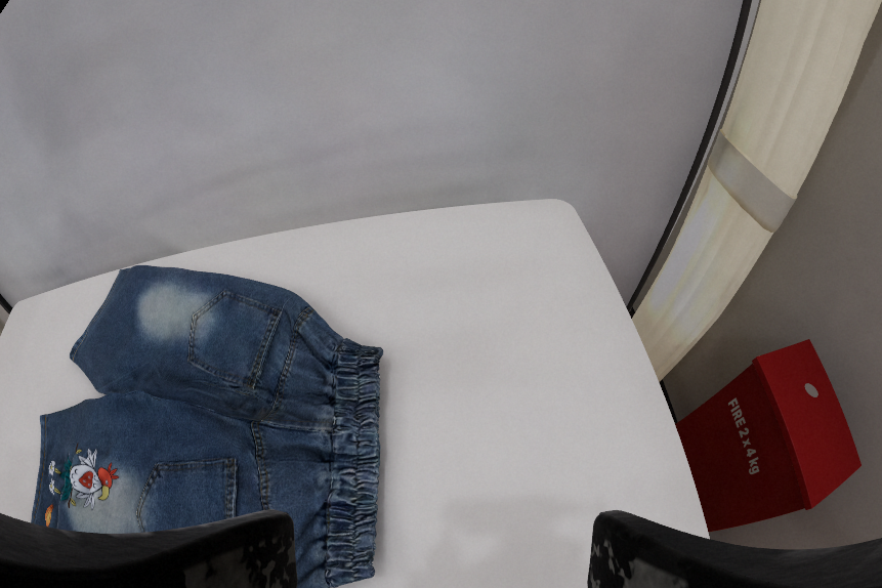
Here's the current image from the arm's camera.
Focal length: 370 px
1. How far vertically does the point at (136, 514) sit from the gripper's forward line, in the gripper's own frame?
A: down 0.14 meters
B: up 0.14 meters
A
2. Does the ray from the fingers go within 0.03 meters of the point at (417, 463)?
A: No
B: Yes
A
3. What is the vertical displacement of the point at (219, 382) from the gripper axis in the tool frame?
Up 0.01 meters.
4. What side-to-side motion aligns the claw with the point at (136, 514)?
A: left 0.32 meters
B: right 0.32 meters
A
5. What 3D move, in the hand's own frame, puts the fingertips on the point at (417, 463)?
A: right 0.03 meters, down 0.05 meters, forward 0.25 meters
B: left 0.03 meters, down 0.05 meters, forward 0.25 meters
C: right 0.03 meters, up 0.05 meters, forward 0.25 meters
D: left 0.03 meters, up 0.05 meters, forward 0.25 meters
B
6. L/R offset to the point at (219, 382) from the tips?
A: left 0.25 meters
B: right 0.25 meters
A
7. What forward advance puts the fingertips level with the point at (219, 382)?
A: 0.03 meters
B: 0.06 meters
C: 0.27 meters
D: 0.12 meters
C
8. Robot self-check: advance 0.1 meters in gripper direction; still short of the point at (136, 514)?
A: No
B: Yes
B
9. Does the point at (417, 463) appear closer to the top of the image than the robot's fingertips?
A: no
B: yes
B
